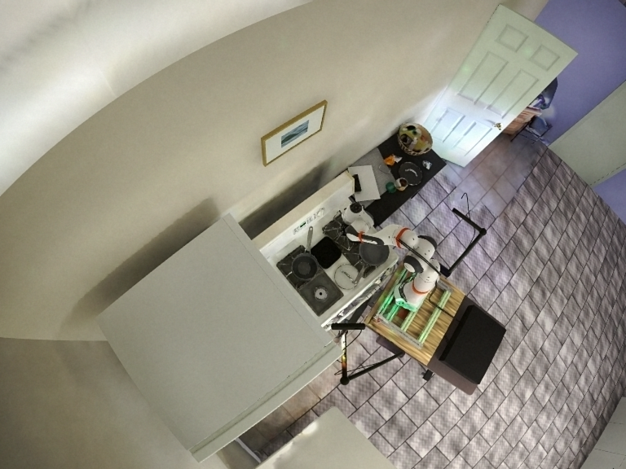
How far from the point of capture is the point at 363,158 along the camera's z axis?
257.1 cm

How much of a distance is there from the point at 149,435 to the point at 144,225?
46.99 inches

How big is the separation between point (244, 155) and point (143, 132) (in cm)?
55.8

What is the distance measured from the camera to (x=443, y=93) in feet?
8.632

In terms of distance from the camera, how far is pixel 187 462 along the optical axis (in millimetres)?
1486

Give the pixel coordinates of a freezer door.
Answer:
(249,419)

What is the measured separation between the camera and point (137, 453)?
3.864 ft

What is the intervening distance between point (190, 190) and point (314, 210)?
0.870 m

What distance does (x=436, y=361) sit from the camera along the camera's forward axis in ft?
6.957

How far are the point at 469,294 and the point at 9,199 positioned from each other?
355.6cm

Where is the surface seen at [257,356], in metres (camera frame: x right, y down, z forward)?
(-0.211, 0.468, 1.180)

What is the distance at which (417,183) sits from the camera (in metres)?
2.542

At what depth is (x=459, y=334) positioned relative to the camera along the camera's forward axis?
6.886ft

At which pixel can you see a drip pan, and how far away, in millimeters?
[305,289], 2081 millimeters

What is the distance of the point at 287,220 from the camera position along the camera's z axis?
189.2 cm

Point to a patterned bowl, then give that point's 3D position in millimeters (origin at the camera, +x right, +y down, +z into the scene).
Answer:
(425,144), at (956, -763, 2577)

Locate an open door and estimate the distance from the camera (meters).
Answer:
(522, 73), 2.057 meters

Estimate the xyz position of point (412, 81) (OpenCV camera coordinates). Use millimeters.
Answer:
(650, -995, 1896)

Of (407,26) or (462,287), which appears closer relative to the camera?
(407,26)

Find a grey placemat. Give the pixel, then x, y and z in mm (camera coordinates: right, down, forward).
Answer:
(372, 159), at (481, -614, 2577)

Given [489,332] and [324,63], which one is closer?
[324,63]

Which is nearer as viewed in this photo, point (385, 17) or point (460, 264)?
point (385, 17)
